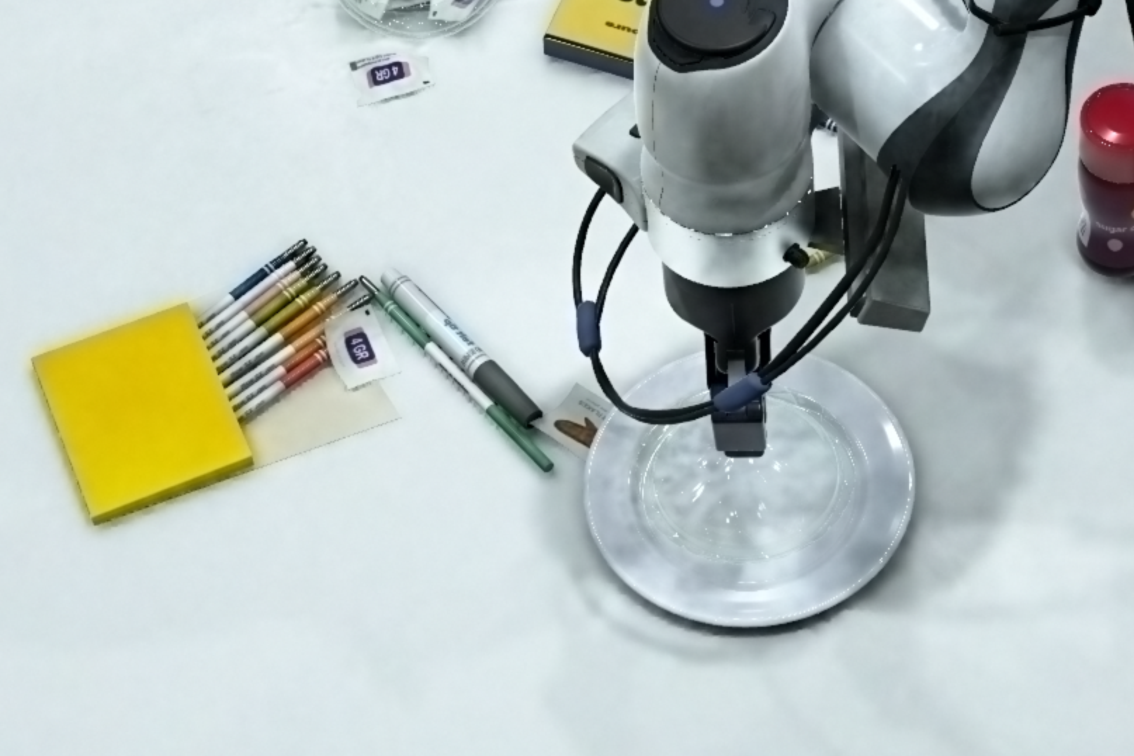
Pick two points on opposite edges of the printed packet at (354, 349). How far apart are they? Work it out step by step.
Real size ≈ 3.4 cm
Edge pixels: (331, 360), (384, 337)
Size in pixels = sqrt((384 - 331)^2 + (360 - 337)^2) = 58 px
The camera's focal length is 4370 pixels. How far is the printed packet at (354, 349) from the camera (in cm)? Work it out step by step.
Depth = focal length * real size / size in pixels = 4370 * 3.4 / 58 = 256.2 cm
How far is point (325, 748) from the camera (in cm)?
237.0
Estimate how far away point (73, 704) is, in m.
2.39
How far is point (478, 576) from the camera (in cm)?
243.1
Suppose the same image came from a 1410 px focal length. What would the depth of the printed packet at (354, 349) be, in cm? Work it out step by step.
Depth = focal length * real size / size in pixels = 1410 * 3.4 / 58 = 82.7 cm
